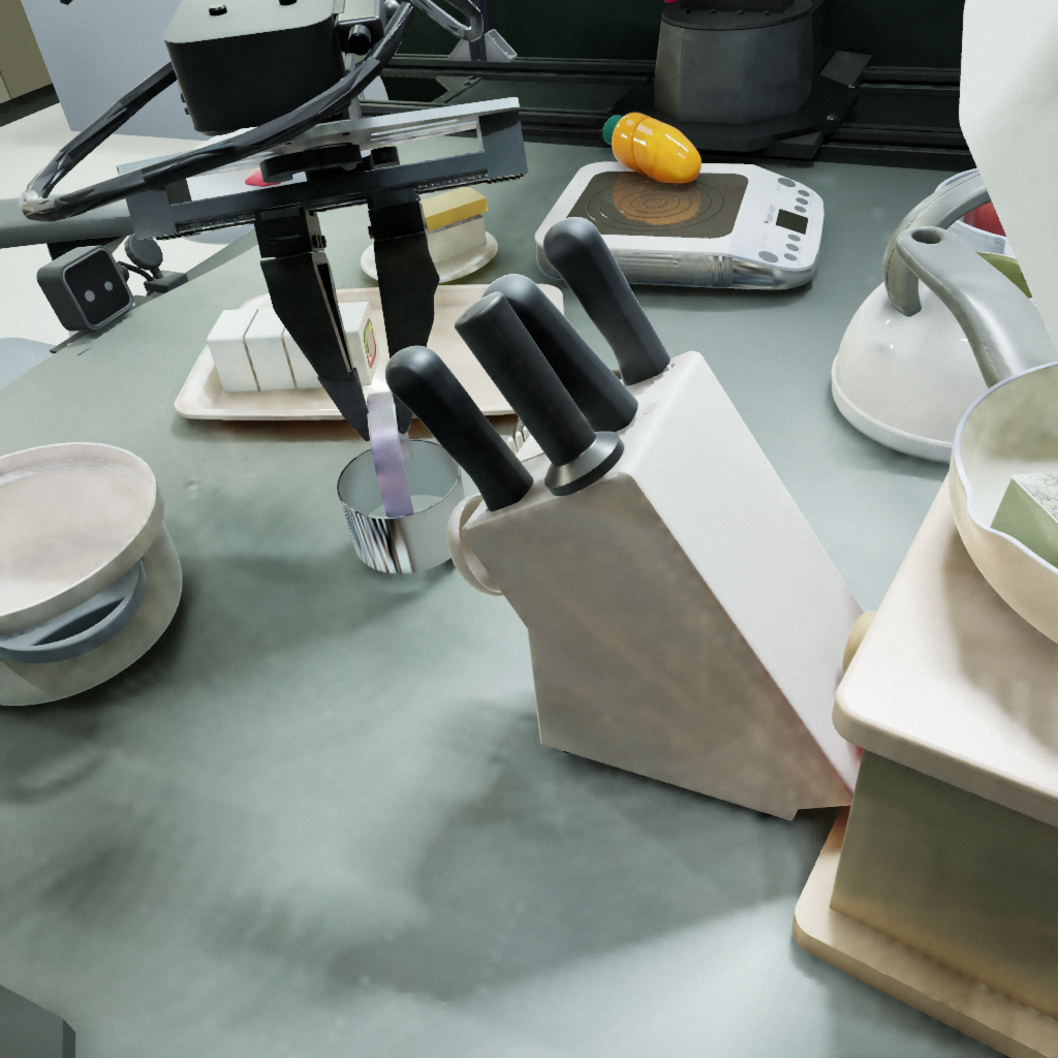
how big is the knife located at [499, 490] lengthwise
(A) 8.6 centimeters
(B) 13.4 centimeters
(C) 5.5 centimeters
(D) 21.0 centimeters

C

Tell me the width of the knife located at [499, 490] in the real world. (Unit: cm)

1.5 centimeters

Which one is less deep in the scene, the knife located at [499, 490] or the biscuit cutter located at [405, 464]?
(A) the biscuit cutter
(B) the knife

B

